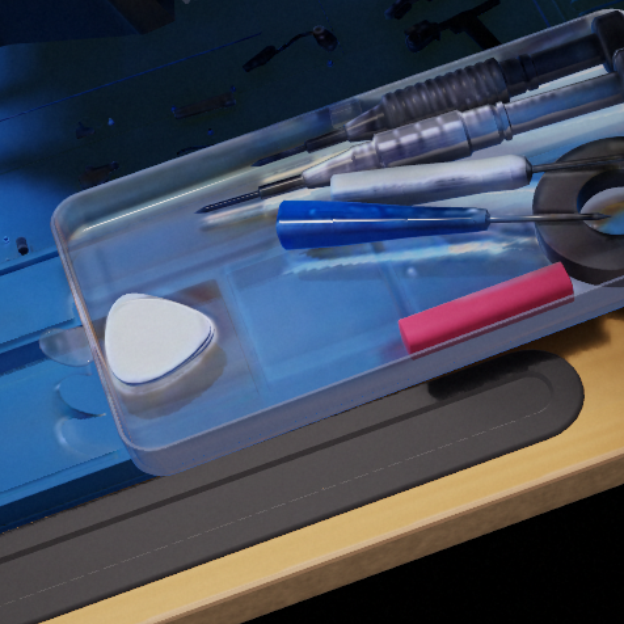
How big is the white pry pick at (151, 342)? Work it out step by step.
True size ≈ 2.7 cm
Opposite edges: (104, 342), (205, 342)
Apparent size = 205 - 104 = 101 px
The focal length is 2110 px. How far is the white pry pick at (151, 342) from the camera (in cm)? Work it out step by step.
Distance from the camera = focal length × true size / apparent size = 2110 × 2.7 / 101 = 56.4 cm
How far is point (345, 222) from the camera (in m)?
0.566
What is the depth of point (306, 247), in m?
0.573
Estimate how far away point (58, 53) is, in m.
0.649
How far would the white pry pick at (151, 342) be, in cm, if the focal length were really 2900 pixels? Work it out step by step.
Distance from the camera = focal length × true size / apparent size = 2900 × 2.7 / 101 = 77.5 cm
